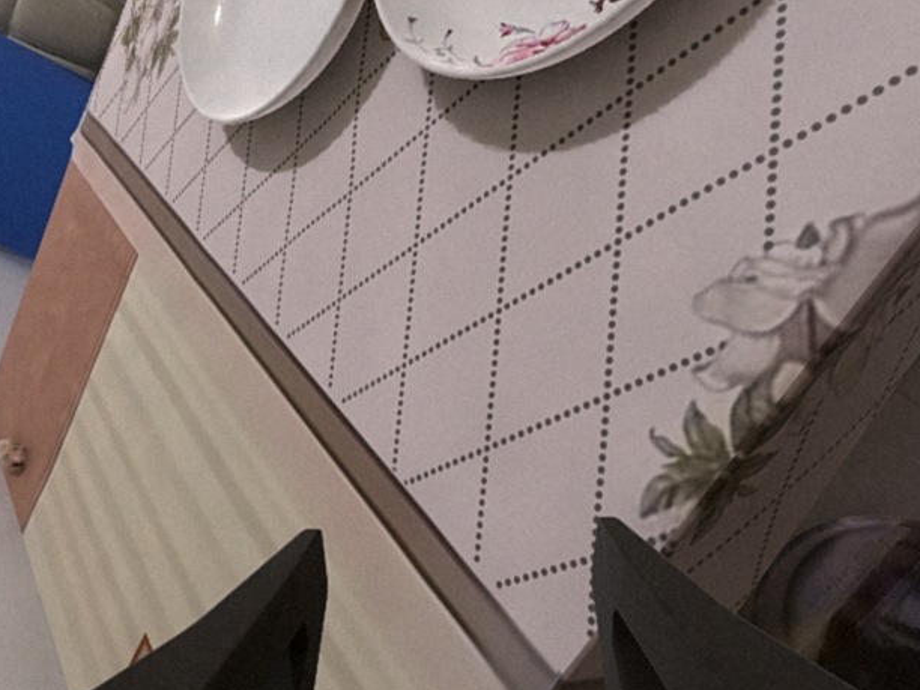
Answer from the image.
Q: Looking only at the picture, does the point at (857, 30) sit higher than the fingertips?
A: Yes.
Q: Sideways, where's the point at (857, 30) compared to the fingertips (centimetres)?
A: Right 13.3 cm.
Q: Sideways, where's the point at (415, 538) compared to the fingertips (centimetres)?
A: Left 2.1 cm.
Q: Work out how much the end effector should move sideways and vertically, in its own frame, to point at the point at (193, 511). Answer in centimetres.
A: Left 18.4 cm and down 21.7 cm.
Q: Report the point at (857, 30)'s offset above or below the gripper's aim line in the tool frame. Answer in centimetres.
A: Up 8.0 cm.
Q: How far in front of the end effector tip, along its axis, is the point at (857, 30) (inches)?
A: 6.4 in.
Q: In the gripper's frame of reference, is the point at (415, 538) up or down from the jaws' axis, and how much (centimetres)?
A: Down 14.2 cm.
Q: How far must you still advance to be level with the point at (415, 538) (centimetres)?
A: 16.1 cm.
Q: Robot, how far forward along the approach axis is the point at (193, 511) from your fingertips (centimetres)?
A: 26.9 cm.
